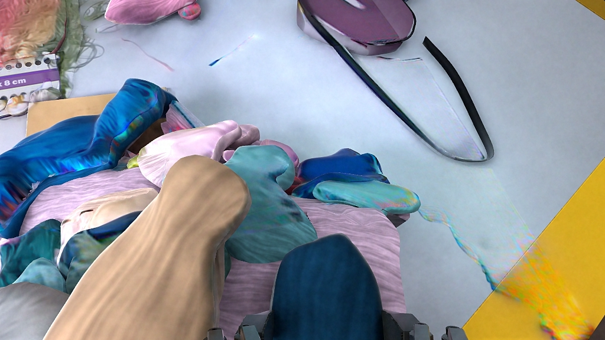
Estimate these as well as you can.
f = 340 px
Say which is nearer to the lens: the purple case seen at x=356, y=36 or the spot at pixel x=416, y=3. The purple case seen at x=356, y=36
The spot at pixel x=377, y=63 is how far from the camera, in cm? ~63.1 centimetres
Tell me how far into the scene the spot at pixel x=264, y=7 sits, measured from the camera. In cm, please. ~66.5 centimetres
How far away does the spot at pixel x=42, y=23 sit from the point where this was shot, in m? ~0.579 metres
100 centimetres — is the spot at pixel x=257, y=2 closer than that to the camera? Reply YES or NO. YES
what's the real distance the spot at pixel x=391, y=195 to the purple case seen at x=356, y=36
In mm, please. ~351 millimetres
